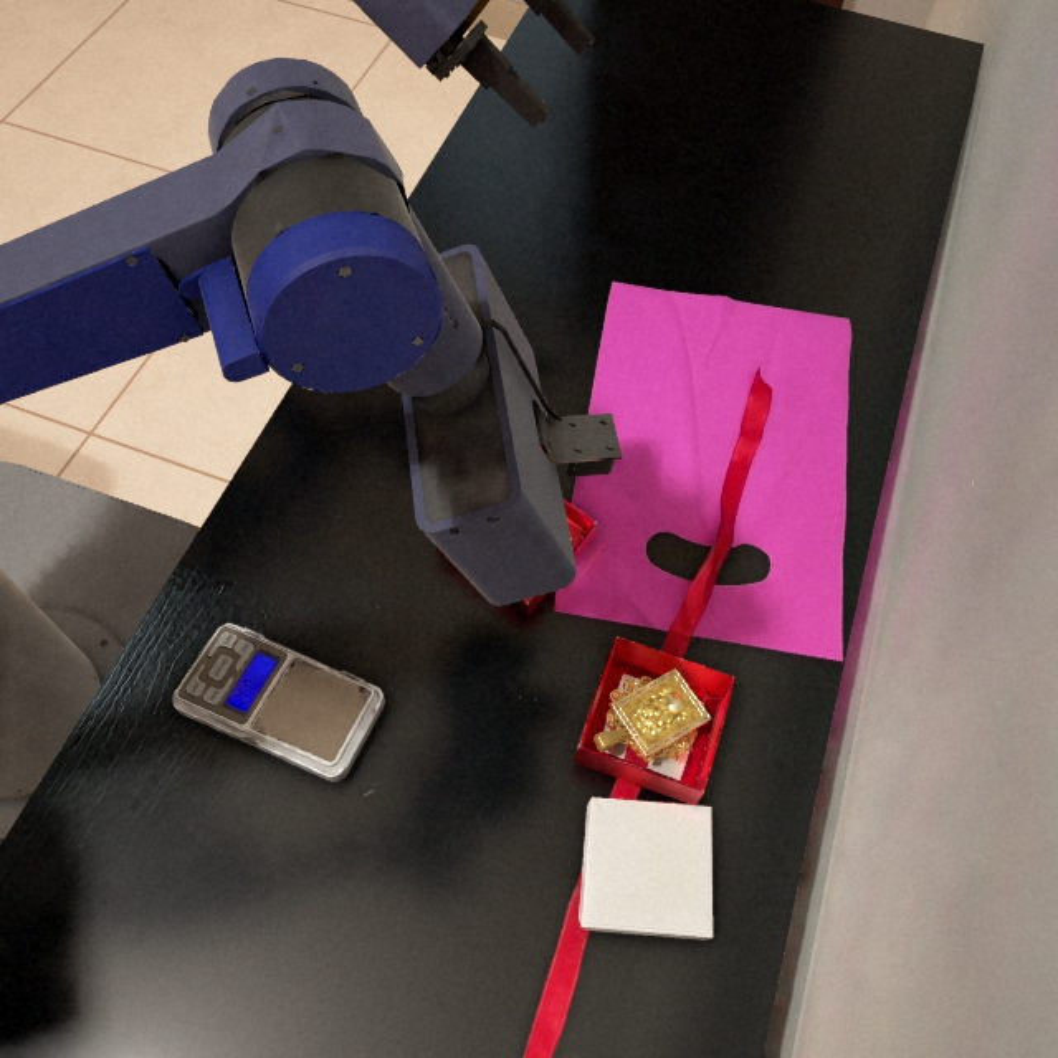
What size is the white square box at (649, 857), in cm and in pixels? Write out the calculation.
Actual size ≈ 7.4 cm
Edges: (644, 935), (653, 801)
Size in pixels = √((653 − 644)² + (935 − 801)²) = 134 px
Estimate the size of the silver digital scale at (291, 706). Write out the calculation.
Actual size ≈ 11.7 cm
Edges: (195, 662), (365, 738)
Size in pixels = √((365 − 195)² + (738 − 662)²) = 186 px
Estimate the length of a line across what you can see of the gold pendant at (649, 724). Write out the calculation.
Actual size ≈ 3.9 cm
Edges: (630, 692), (663, 748)
Size in pixels = √((663 − 630)² + (748 − 692)²) = 65 px
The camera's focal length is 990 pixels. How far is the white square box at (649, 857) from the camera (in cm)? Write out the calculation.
Distance = focal length × actual size ÷ size in pixels = 990 × 7.4 ÷ 134 = 54.7 cm
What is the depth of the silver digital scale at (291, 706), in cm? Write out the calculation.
Distance = focal length × actual size ÷ size in pixels = 990 × 11.7 ÷ 186 = 62.3 cm
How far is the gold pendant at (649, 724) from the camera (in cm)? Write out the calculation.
Distance = focal length × actual size ÷ size in pixels = 990 × 3.9 ÷ 65 = 59.4 cm
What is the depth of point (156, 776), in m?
0.592
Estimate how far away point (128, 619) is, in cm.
110.0
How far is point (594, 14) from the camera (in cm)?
101.0
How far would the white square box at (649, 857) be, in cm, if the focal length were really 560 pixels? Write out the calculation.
Distance = focal length × actual size ÷ size in pixels = 560 × 7.4 ÷ 134 = 30.9 cm
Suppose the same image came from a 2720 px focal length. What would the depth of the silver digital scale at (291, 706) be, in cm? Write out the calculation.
Distance = focal length × actual size ÷ size in pixels = 2720 × 11.7 ÷ 186 = 171.1 cm
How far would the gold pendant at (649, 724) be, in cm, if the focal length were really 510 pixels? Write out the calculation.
Distance = focal length × actual size ÷ size in pixels = 510 × 3.9 ÷ 65 = 30.6 cm
